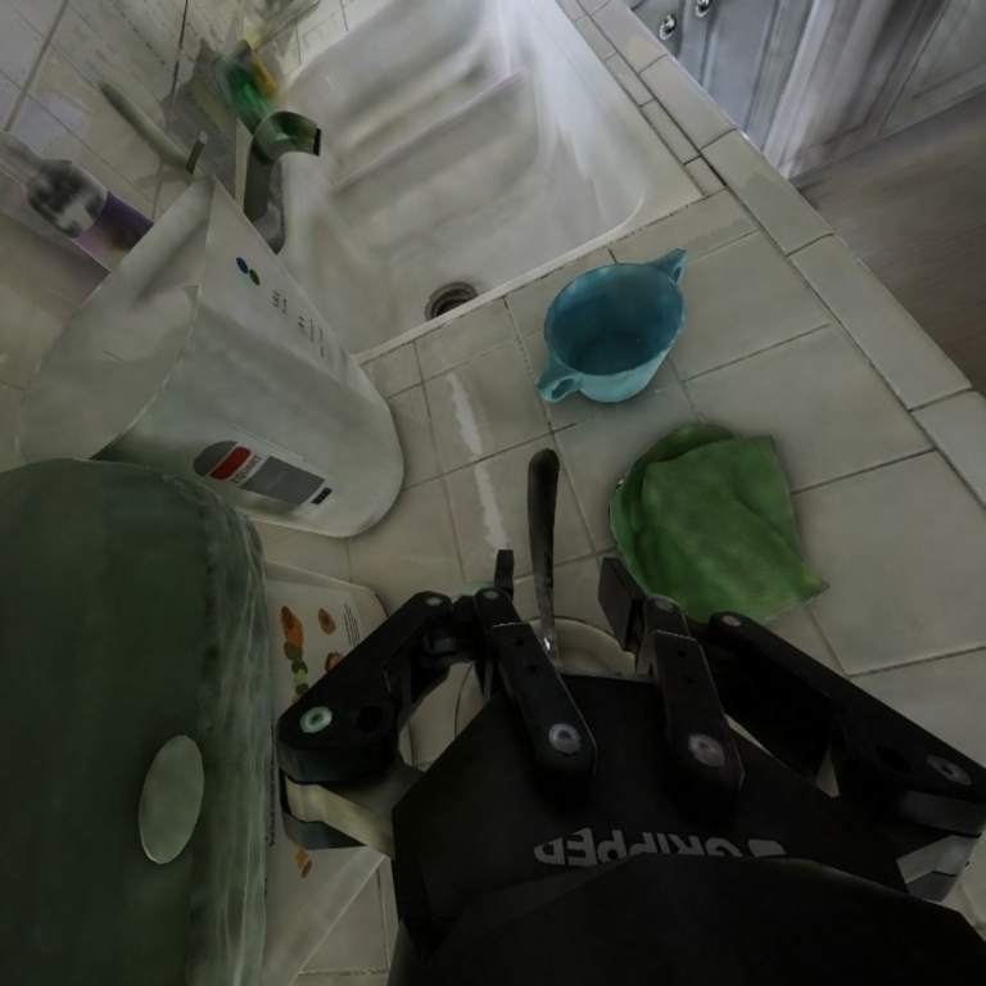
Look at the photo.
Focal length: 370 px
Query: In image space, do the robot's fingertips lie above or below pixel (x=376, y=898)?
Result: The robot's fingertips appear above pixel (x=376, y=898) in the picture.
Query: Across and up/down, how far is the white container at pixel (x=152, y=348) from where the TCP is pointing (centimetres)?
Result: Translate 27.0 cm left and 10.9 cm up.
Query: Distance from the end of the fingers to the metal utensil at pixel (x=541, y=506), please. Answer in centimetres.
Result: Around 5.5 cm, I'd say.
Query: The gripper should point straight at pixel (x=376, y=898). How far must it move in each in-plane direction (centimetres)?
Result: Move 11.3 cm left and 27.0 cm down.
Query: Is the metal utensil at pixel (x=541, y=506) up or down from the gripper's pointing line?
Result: You'd move up.
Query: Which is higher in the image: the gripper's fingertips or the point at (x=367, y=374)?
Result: In the image, the point at (x=367, y=374) appears higher than the gripper's fingertips.
